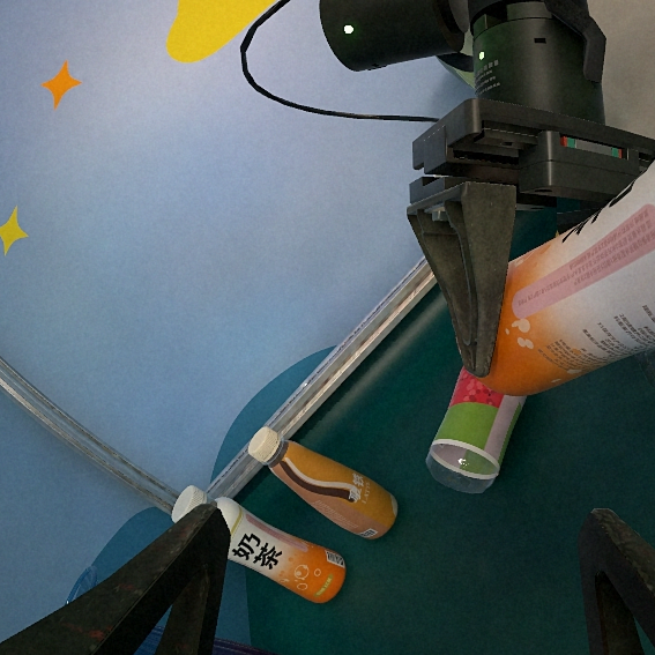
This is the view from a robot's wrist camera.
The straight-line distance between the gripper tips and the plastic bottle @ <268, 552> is 0.34 m.
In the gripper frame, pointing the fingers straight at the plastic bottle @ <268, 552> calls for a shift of 0.12 m to the left and 0.27 m down.
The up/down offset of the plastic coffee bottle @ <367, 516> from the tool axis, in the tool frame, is 0.26 m down.
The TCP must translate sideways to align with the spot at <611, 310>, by 0.06 m to the right.
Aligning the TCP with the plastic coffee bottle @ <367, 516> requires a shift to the left.
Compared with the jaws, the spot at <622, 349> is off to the right.
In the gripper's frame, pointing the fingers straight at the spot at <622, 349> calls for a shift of 0.07 m to the right and 0.02 m up.
